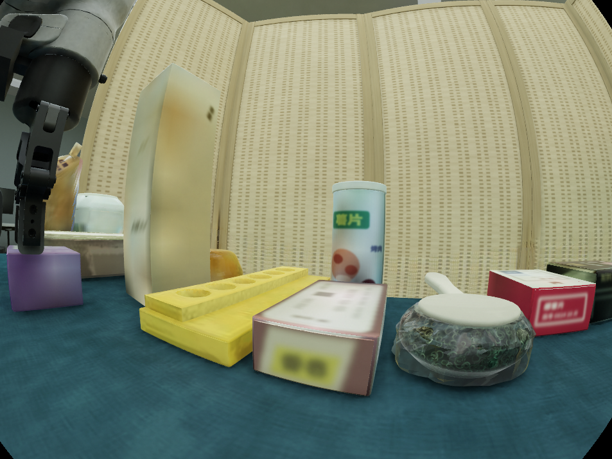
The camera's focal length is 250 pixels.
the beige carton at pixel (176, 204) distance from lens (m): 0.197
depth at the purple box at pixel (26, 273) (m): 0.104
the white canister at pixel (365, 241) depth value (m): 0.233
further back: point (180, 422) or point (418, 160): point (418, 160)
point (104, 113) depth beyond point (108, 27) (m): 0.342
